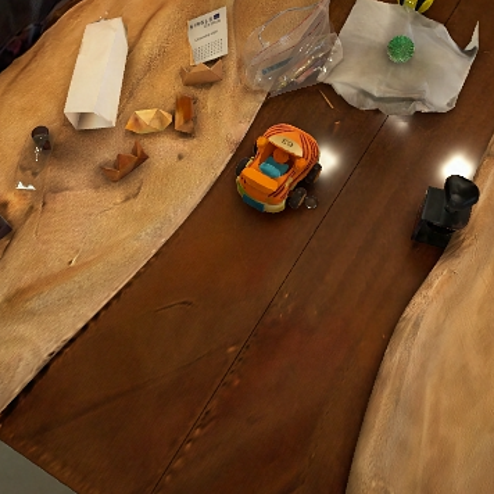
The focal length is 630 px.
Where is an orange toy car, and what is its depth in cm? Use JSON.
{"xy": [261, 186], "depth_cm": 78.1}
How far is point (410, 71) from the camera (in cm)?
90.6
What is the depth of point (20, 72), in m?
0.915
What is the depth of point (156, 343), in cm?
77.5
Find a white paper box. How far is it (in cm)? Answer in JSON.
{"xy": [93, 68], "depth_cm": 83.8}
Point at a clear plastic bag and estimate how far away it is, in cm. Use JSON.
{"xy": [275, 47], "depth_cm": 83.9}
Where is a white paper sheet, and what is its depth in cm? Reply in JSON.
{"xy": [415, 82], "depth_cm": 89.7}
